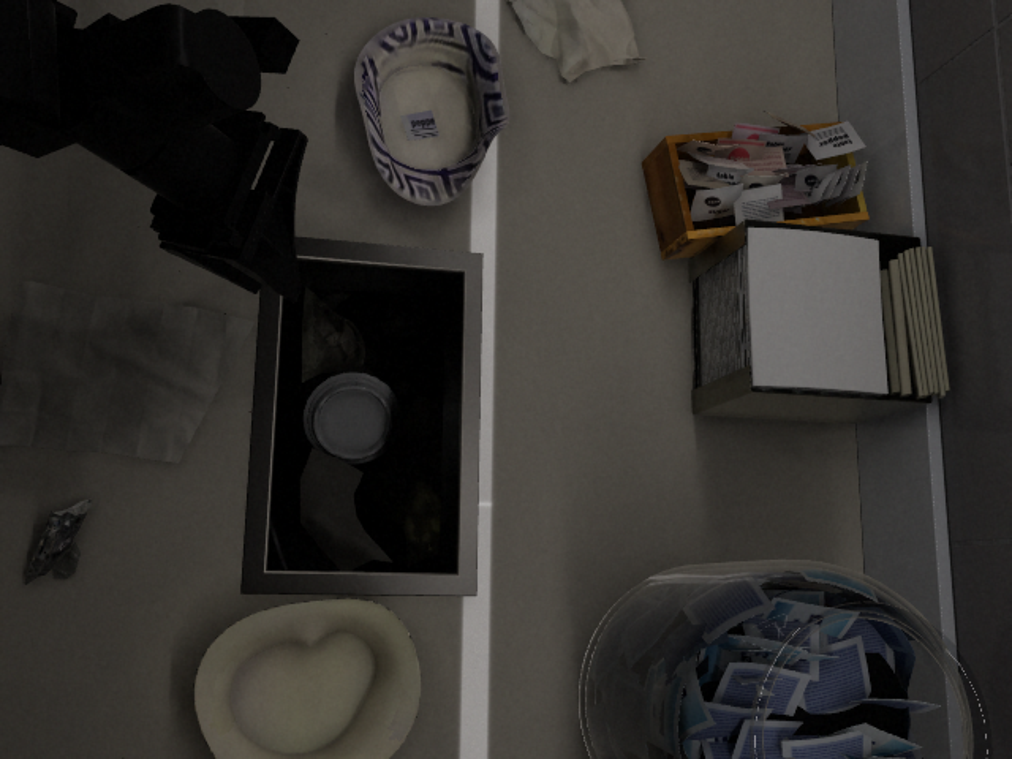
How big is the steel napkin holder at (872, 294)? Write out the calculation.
Actual size ≈ 20.0 cm
Edge pixels: (694, 321), (940, 321)
Apparent size = 940 − 694 = 246 px
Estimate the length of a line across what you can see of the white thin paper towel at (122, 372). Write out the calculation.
Actual size ≈ 12.1 cm
Edge pixels: (110, 453), (134, 300)
Apparent size = √((134 − 110)² + (453 − 300)²) = 155 px
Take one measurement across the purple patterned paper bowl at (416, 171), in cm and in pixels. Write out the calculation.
Actual size ≈ 12.4 cm
Edge pixels: (365, 126), (505, 91)
Apparent size = √((505 − 365)² + (126 − 91)²) = 144 px
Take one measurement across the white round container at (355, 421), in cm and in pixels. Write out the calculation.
Actual size ≈ 9.6 cm
Edge pixels: (318, 384), (385, 451)
Apparent size = √((385 − 318)² + (451 − 384)²) = 95 px
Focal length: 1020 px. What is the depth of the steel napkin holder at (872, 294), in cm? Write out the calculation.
Depth = focal length × actual size ÷ apparent size = 1020 × 20.0 ÷ 246 = 82.9 cm
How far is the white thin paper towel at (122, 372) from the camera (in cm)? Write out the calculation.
Depth = focal length × actual size ÷ apparent size = 1020 × 12.1 ÷ 155 = 79.6 cm
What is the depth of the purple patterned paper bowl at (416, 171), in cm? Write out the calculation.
Depth = focal length × actual size ÷ apparent size = 1020 × 12.4 ÷ 144 = 87.8 cm
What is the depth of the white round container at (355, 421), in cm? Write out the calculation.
Depth = focal length × actual size ÷ apparent size = 1020 × 9.6 ÷ 95 = 103.1 cm
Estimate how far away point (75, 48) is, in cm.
56.5
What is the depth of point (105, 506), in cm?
76.8
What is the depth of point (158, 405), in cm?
78.7
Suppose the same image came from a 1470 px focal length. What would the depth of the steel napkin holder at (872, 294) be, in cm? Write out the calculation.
Depth = focal length × actual size ÷ apparent size = 1470 × 20.0 ÷ 246 = 119.5 cm
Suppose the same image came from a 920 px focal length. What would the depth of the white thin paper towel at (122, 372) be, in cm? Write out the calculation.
Depth = focal length × actual size ÷ apparent size = 920 × 12.1 ÷ 155 = 71.8 cm
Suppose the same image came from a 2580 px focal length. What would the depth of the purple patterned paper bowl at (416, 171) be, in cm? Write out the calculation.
Depth = focal length × actual size ÷ apparent size = 2580 × 12.4 ÷ 144 = 222.2 cm
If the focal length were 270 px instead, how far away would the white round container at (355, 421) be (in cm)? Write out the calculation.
Depth = focal length × actual size ÷ apparent size = 270 × 9.6 ÷ 95 = 27.3 cm
